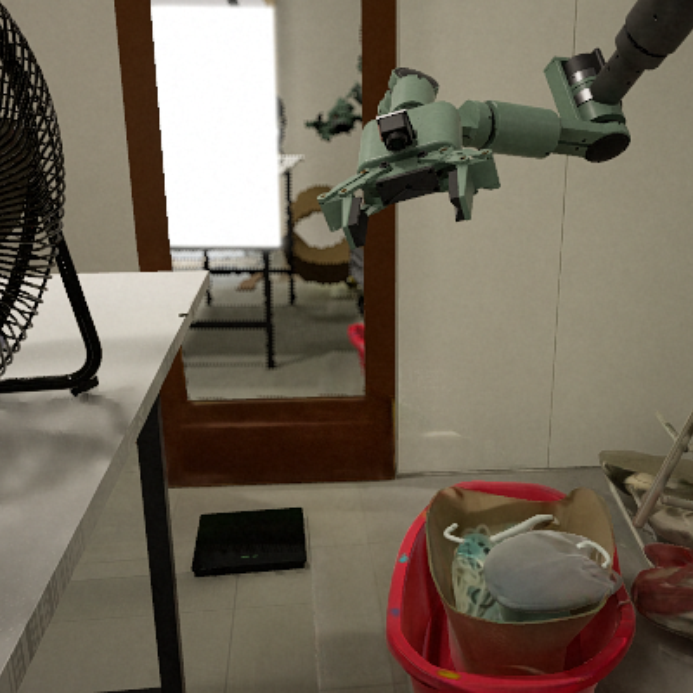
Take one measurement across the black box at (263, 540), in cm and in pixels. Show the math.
Actual span ≈ 26.2 cm
Opposite edges: (195, 545), (304, 538)
Span in the image = √((304 - 195)² + (545 - 538)²) = 109 px
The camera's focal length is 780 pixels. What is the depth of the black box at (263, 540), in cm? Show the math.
Distance = focal length · actual span / span in the image = 780 · 26.2 / 109 = 187.5 cm
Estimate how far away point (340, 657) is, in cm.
153.9
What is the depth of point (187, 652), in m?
1.554
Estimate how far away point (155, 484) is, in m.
1.046
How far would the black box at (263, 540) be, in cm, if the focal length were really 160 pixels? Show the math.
Distance = focal length · actual span / span in the image = 160 · 26.2 / 109 = 38.5 cm
